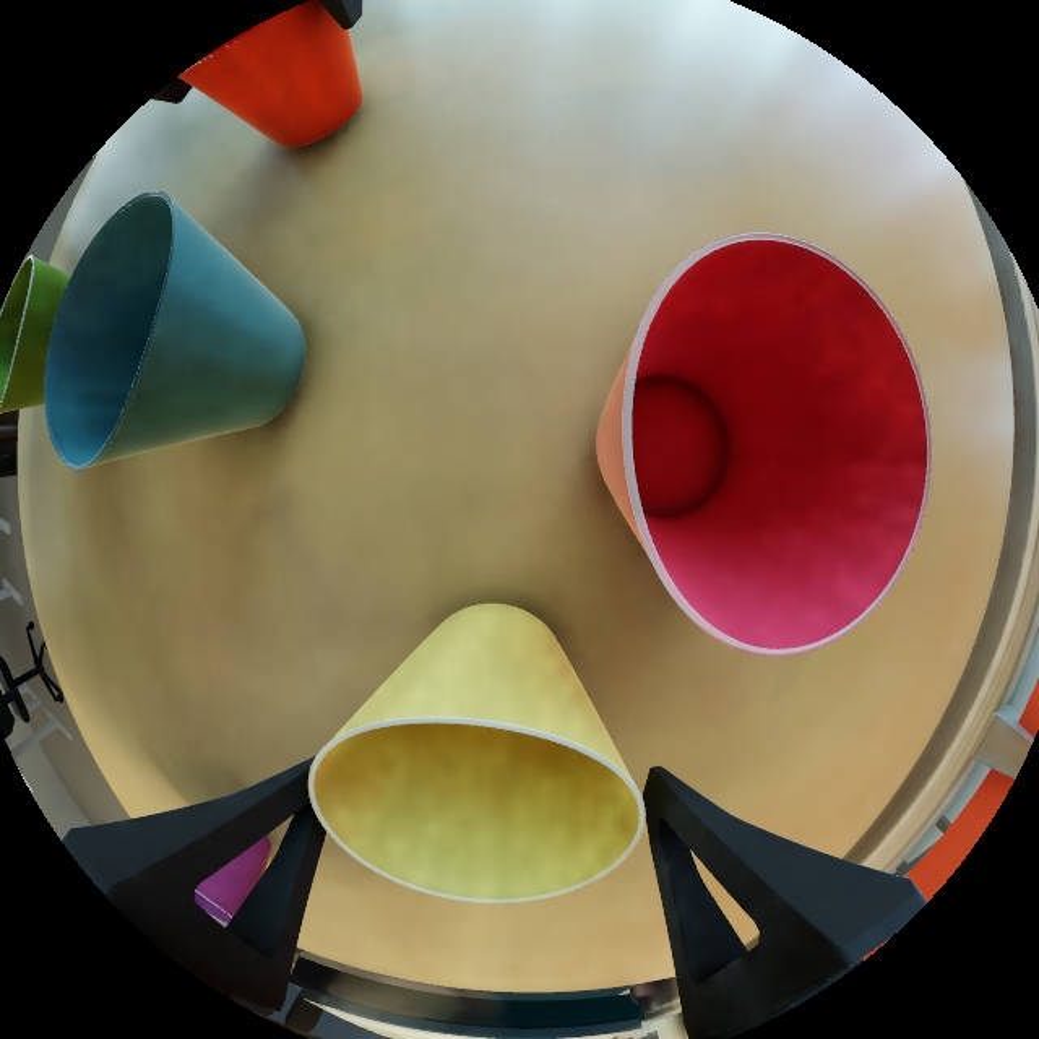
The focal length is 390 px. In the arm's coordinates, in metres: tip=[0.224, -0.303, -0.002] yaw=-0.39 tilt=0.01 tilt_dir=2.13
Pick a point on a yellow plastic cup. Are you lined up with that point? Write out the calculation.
Yellow plastic cup: pixel (424, 801)
Where the gripper would land: (497, 671)
Gap right in the image ≈ -0.023 m
Gap up in the image ≈ -0.023 m
Image right, in the arm's axes = (cos(yaw), sin(yaw)) = (cos(-0.39), sin(-0.39)) = (0.925, -0.380)
Image up, in the arm's axes = (-sin(yaw), cos(yaw)) = (0.380, 0.925)
Move = gap right · image right + gap up · image up = -0.023 · (0.925, -0.380) + (-0.023) · (0.380, 0.925) = (-0.030, -0.013) m
Goal = tip + move = (0.224, -0.303) + (-0.030, -0.013) = (0.194, -0.316) m
Distance to move = √((-0.030)² + (-0.013)²) = 0.033 m
Lined up (within 0.02 m)? 0.033 ≥ 0.02, so no
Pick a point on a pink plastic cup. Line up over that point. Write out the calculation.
Pink plastic cup: pixel (750, 388)
Where the gripper would land: (497, 671)
Gap right in the image ≈ 0.085 m
Gap up in the image ≈ 0.111 m
Image right, in the arm's axes = (cos(yaw), sin(yaw)) = (cos(-0.39), sin(-0.39)) = (0.925, -0.380)
Image up, in the arm's axes = (-sin(yaw), cos(yaw)) = (0.380, 0.925)
Move = gap right · image right + gap up · image up = 0.085 · (0.925, -0.380) + 0.111 · (0.380, 0.925) = (0.121, 0.070) m
Goal = tip + move = (0.224, -0.303) + (0.121, 0.070) = (0.345, -0.233) m
Distance to move = √(0.121² + 0.070²) = 0.140 m
Lined up already (within 0.02 m)? 0.140 ≥ 0.02, so no
